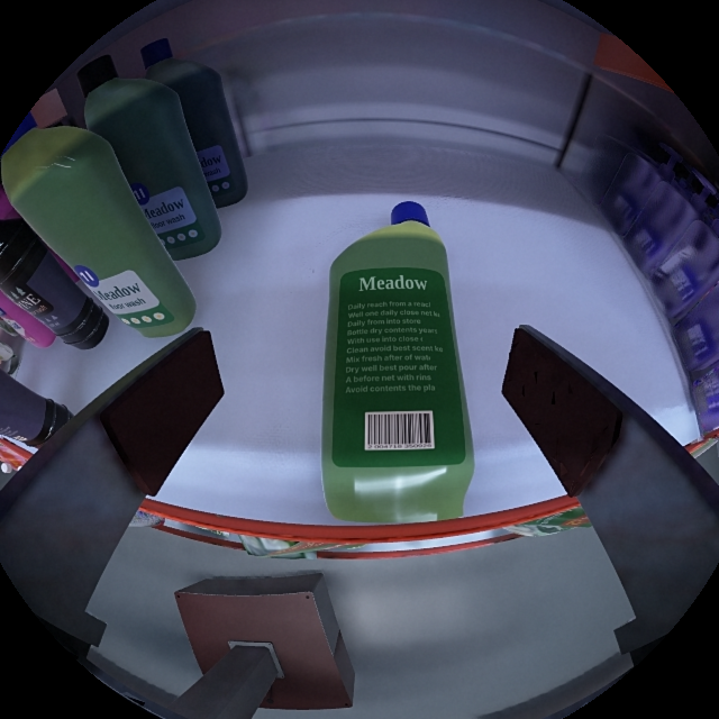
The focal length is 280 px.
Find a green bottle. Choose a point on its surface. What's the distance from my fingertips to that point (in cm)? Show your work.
Where the fingertips would meet: at (360, 362), depth ≈ 7.6 cm
Green bottle: at (389, 407), depth ≈ 13.2 cm
Ahead = object depth - fingertip depth = 13.2 - 7.6 = 5.6 cm
Right of the fingertips ≈ 1.4 cm
Down from the fingertips ≈ 2.2 cm
Straight-line distance = √(ahead² + right² + down²) = √(5.6² + 1.4² + 2.2²) = 6.2 cm
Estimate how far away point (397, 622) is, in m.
0.863
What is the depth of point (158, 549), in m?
0.978
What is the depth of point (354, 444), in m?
0.128
